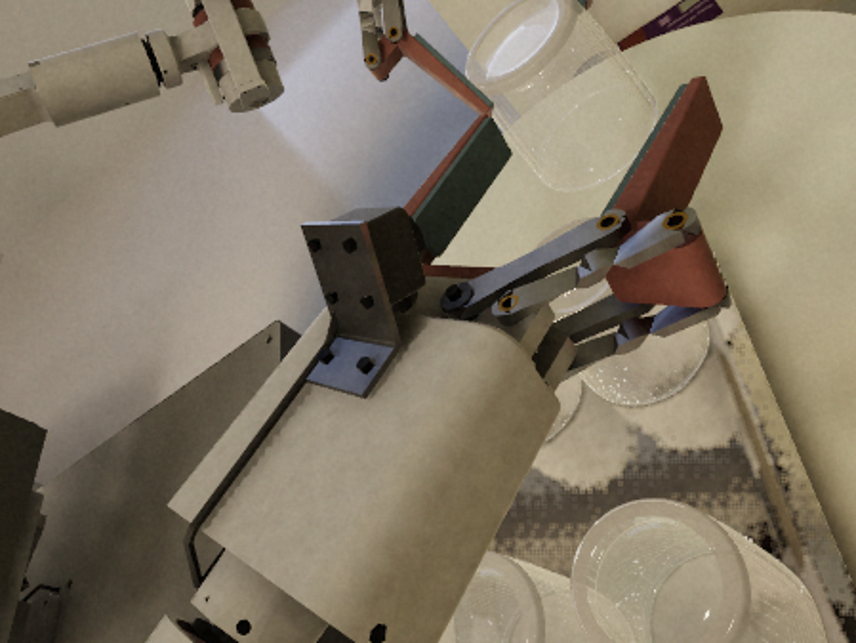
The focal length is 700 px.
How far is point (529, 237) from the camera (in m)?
0.549
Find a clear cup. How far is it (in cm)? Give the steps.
Position in the image: (609, 113)
Opposite edges: (499, 12), (622, 169)
Size in pixels = √((622 − 499)² + (169 − 12)²) = 199 px
Actual size ≈ 11.6 cm
Depth = focal length × actual size ÷ size in pixels = 700 × 11.6 ÷ 199 = 40.8 cm
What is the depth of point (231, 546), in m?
0.174
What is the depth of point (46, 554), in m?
0.869
